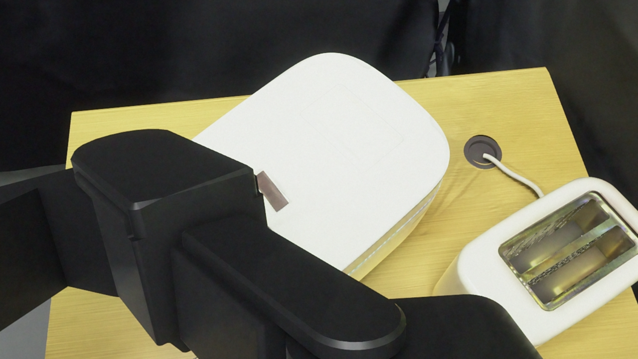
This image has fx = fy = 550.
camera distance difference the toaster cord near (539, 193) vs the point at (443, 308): 550 millimeters
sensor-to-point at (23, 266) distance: 393 millimeters
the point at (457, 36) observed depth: 1257 millimeters
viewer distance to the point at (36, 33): 1078 millimeters
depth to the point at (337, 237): 580 millimeters
